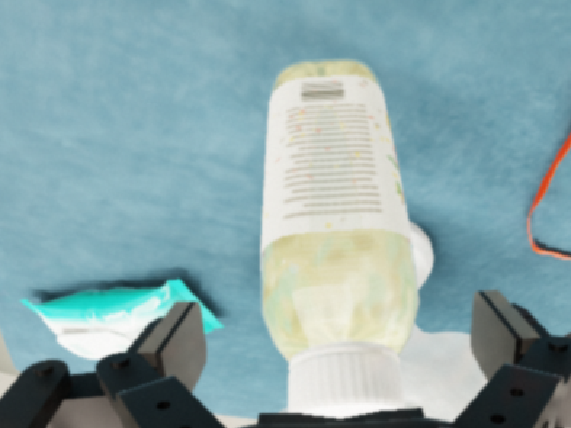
Could you tell me the width of the drink bottle at (307, 264)?
(a) 5.5 cm (b) 11.4 cm (c) 1.3 cm (d) 2.7 cm
Answer:
a
